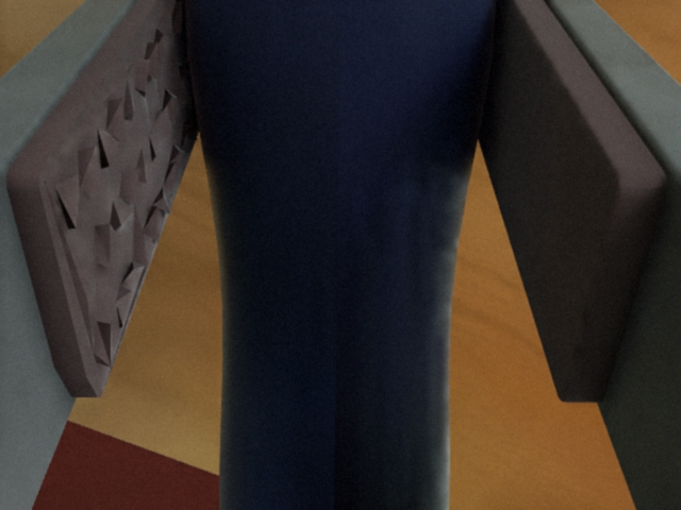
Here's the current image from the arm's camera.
Q1. What's the depth of the surface at column 292, row 69 in this frame, in inches? Reply in plain English.
A1. Relative to the camera, the surface at column 292, row 69 sits at a depth of 2.7 in.

Q2. Can you tell how far the surface at column 669, row 150 is from the camera, in inches? Reply in plain English.
A2. The camera is separated from the surface at column 669, row 150 by 1.8 in.

Q3. how far away is the surface at column 292, row 69 from the surface at column 551, row 34
Report lengths in inches. Reply in plain English.
A3. The estimated distance from the surface at column 292, row 69 to the surface at column 551, row 34 is 0.9 in.

Q4. How far would I have to move to get from the surface at column 106, row 465 to the surface at column 669, row 150 in a straight line, in inches? Reply in plain English.
A4. The 3D distance between the surface at column 106, row 465 and the surface at column 669, row 150 comes to 19.1 in.

Q5. dist the surface at column 374, row 153 to the surface at column 92, row 406, in inches? Reply in plain English.
A5. The real-world distance between the surface at column 374, row 153 and the surface at column 92, row 406 is approximately 6.3 in.

Q6. Tell me the distance from the viewpoint to the surface at column 402, row 288. Report lengths in inches. Reply in plain English.
A6. Measured from the camera, the surface at column 402, row 288 is 3.1 in away.

Q7. How far from the camera would you say the surface at column 374, row 153 is, in inches? Reply in plain English.
A7. From the lens, the surface at column 374, row 153 is about 2.8 in away.

Q8. At what distance from the camera does the surface at column 551, row 34 appear, in inches? Reply in plain English.
A8. The range from the camera to the surface at column 551, row 34 is 2.5 in.

